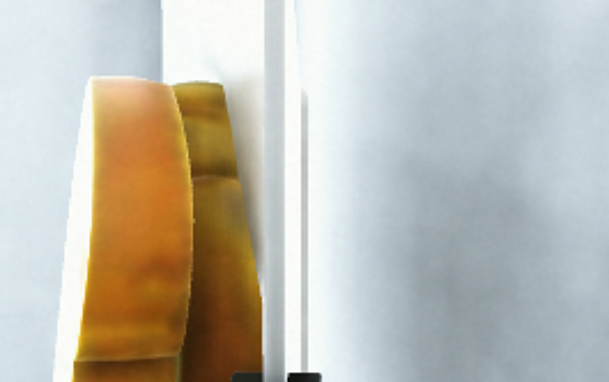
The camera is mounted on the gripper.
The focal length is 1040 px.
The camera sees the bread slice at (139, 194) at a depth of 21.0 cm.
Along the camera's viewing axis, the surface at (368, 295) is 30.9 cm out.
The surface at (359, 284) is at a depth of 31.9 cm.
